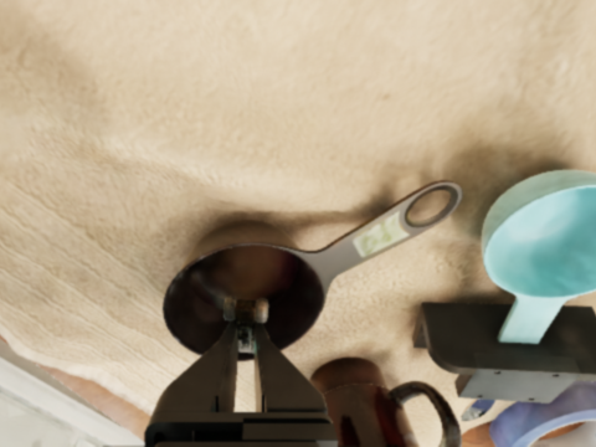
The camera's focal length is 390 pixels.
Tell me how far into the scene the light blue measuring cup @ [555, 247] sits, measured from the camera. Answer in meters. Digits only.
0.230
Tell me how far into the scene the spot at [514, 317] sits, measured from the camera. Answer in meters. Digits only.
0.231
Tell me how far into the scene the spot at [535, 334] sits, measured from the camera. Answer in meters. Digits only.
0.240
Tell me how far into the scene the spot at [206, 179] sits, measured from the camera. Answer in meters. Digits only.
0.188
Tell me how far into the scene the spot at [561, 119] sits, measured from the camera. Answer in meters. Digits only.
0.204
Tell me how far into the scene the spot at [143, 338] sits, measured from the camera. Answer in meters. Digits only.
0.268
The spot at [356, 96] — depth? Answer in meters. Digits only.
0.196
